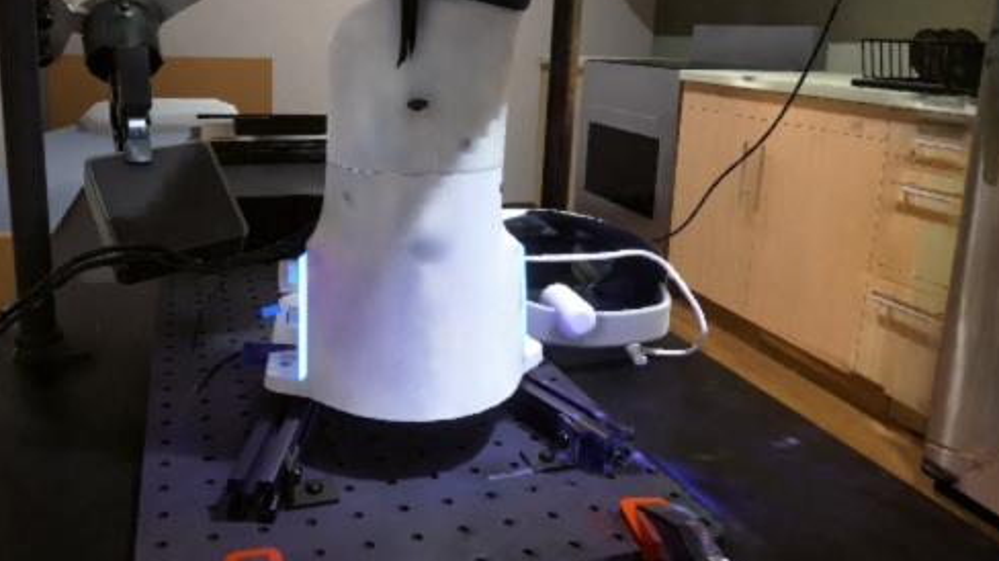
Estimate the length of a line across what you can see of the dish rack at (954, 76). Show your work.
True size: about 13.1 cm
Edge pixels: (918, 92), (920, 39)
Size in the image = sqrt((920 - 918)^2 + (92 - 39)^2) = 53 px
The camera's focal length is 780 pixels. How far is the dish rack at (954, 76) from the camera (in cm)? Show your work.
Distance = focal length * true size / size in the image = 780 * 13.1 / 53 = 192.8 cm
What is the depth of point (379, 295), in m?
0.447
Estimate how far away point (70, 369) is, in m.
0.620
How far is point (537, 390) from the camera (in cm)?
51.8
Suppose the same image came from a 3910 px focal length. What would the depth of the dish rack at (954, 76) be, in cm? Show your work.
Distance = focal length * true size / size in the image = 3910 * 13.1 / 53 = 966.4 cm
